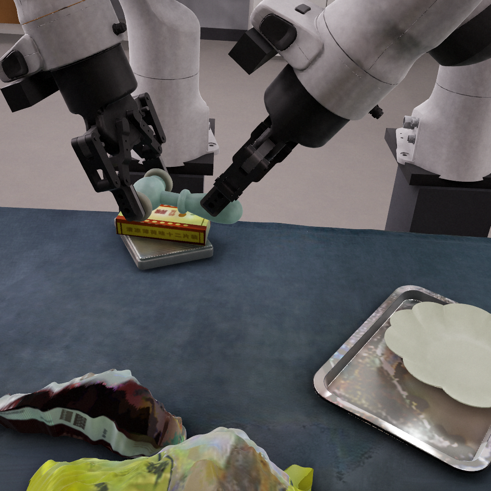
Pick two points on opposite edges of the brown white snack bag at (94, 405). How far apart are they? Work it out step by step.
Physical span ≈ 13.8 cm
Edge pixels: (35, 391), (184, 427)
Span in the image = √((184 - 35)² + (427 - 391)²) = 153 px
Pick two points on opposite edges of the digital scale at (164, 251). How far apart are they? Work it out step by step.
Physical span ≈ 10.9 cm
Edge pixels: (129, 252), (212, 255)
Span in the image = √((212 - 129)² + (255 - 252)²) = 83 px
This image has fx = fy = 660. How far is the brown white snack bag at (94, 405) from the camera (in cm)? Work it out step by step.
Distance from the camera = focal length · physical span / span in the image = 660 · 13.8 / 153 = 59.5 cm
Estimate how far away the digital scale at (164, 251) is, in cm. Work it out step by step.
Distance from the camera = focal length · physical span / span in the image = 660 · 10.9 / 83 = 86.7 cm
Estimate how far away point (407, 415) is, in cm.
64.6
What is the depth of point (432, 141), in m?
1.090
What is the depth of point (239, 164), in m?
0.578
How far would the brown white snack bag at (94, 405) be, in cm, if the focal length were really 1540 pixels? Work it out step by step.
Distance from the camera = focal length · physical span / span in the image = 1540 · 13.8 / 153 = 138.9 cm
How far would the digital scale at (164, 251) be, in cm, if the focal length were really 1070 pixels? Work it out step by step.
Distance from the camera = focal length · physical span / span in the image = 1070 · 10.9 / 83 = 140.5 cm
